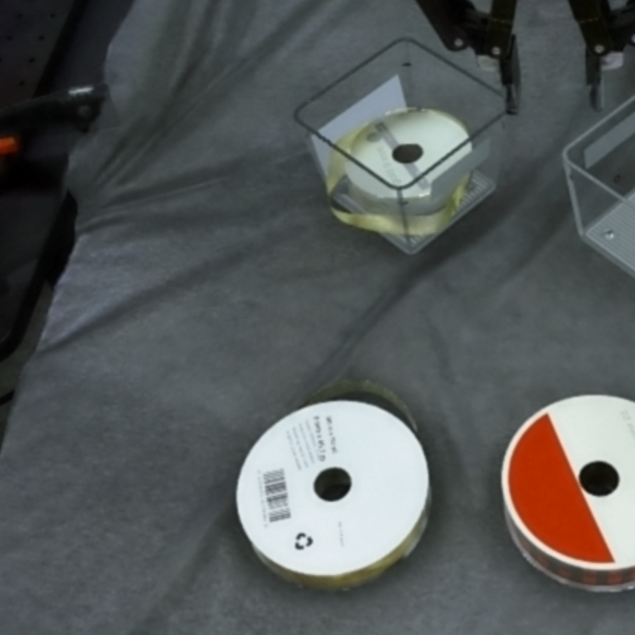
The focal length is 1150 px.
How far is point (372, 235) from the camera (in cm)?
73.4
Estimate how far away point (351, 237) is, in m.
0.73
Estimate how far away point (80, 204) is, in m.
0.77
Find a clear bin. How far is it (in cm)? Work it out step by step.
Location: (393, 71)
Endpoints: (355, 67), (469, 210)
Size in the image = sqrt((469 - 355)**2 + (210 - 67)**2) = 183 px
Actual size ~ 11.6 cm
Distance from the camera = focal length * actual size / size in the image = 1150 * 11.6 / 183 = 72.9 cm
